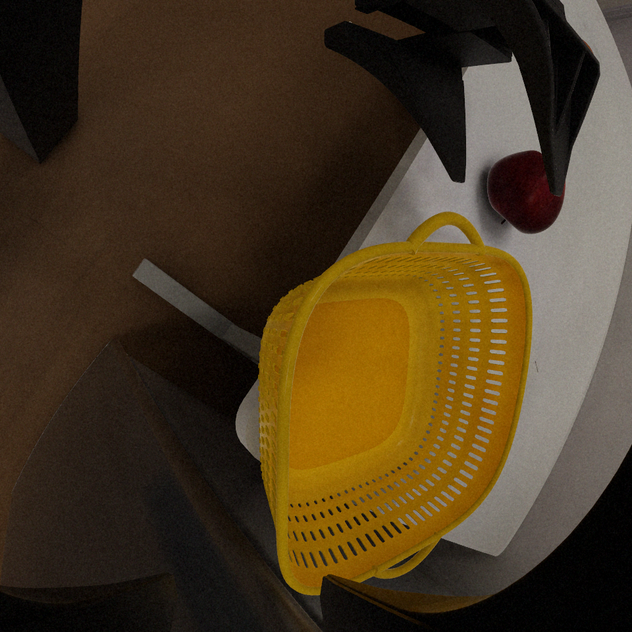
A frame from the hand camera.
In this image, the yellow plastic basket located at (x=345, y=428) sits on the gripper's right.
The planar move that aligns the end effector with pixel (x=357, y=253) is 4.2 cm to the right and 9.3 cm up.
The camera sees the yellow plastic basket at a depth of 27.3 cm.
